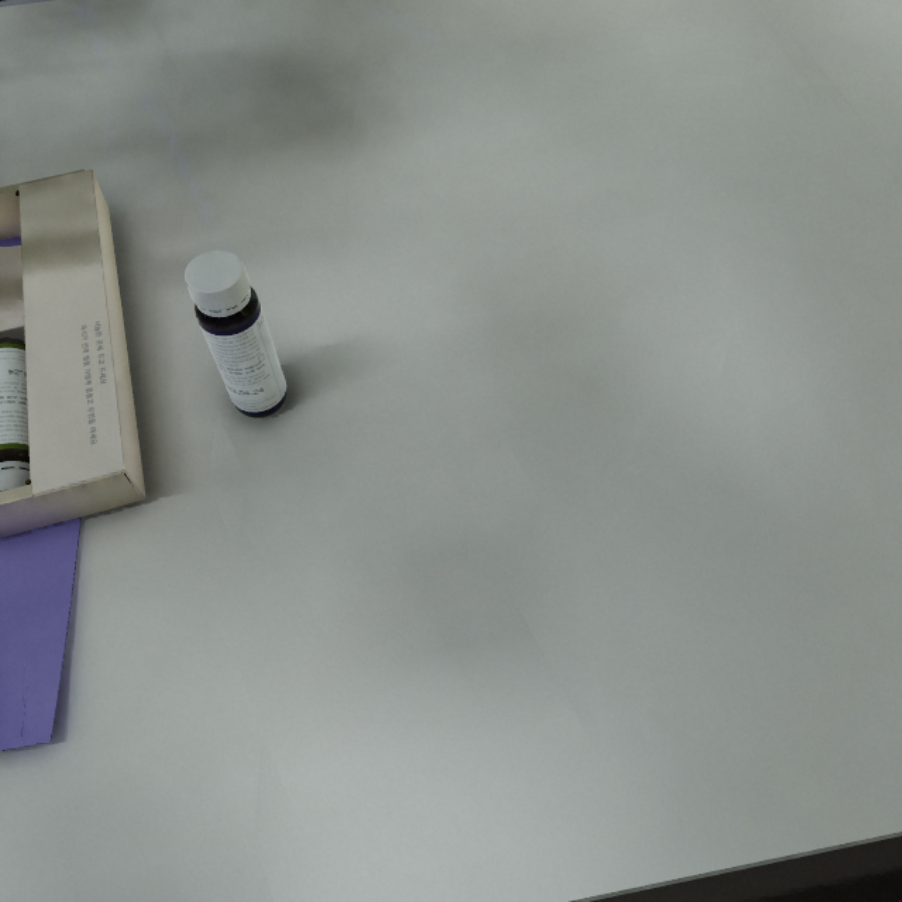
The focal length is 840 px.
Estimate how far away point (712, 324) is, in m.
0.382
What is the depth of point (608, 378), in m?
0.368
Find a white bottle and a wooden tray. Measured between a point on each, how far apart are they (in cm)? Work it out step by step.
White bottle: pixel (245, 374), depth: about 33.3 cm
Wooden tray: pixel (68, 464), depth: about 31.8 cm
Gap across the image: about 7.3 cm
Depth gap = 33.3 - 31.8 = 1.5 cm
Distance = sqrt(gap across the image^2 + depth gap^2) = sqrt(7.3^2 + 1.5^2) = 7.5 cm
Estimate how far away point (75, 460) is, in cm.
31.8
